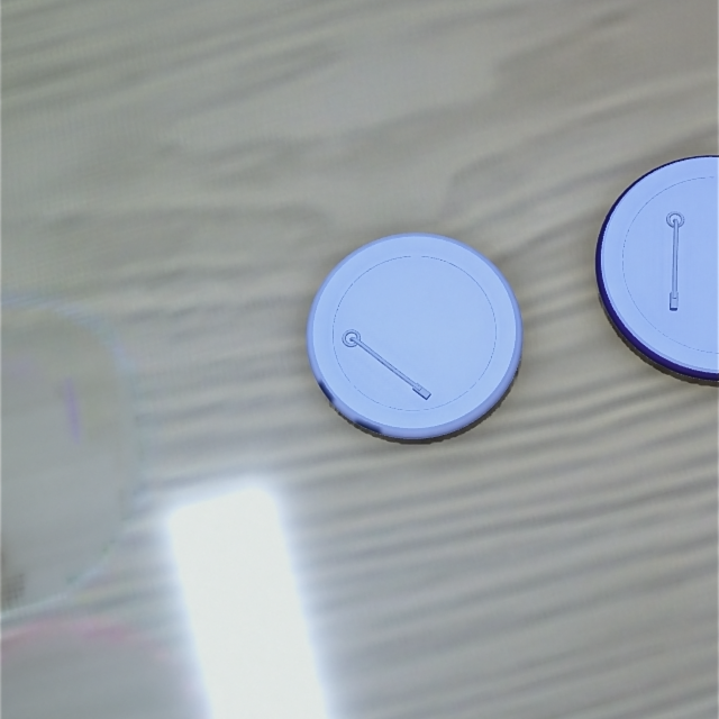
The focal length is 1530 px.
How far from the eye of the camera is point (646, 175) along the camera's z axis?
1.066 ft

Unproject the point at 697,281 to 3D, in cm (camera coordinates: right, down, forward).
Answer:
(7.0, -1.6, 31.8)

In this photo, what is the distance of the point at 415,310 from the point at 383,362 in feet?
0.04

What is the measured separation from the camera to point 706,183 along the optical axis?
12.78 inches

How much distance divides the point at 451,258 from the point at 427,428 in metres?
0.04

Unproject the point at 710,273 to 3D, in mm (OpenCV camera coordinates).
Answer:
(73, -18, 319)

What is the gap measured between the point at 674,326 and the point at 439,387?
0.05 metres

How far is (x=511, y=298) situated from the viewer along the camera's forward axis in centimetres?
31.7

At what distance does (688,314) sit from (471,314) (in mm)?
45

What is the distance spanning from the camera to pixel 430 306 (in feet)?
1.04

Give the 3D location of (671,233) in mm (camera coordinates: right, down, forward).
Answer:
(65, -26, 321)

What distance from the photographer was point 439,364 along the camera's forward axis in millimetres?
314

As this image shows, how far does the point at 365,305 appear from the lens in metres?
0.32

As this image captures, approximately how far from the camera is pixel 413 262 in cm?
32.1

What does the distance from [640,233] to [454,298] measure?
0.04m

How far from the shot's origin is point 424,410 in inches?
12.24

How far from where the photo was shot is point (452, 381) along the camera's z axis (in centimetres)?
31.3
